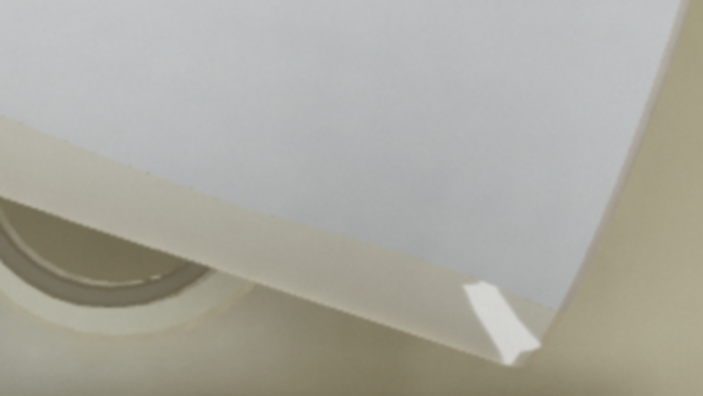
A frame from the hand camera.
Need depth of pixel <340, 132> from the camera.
5.1 in

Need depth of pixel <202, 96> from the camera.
5.1 in

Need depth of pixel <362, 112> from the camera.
5.0 in

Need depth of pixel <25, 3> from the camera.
5.0 in

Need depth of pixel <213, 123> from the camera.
5.1 in

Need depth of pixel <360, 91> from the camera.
5.0 in

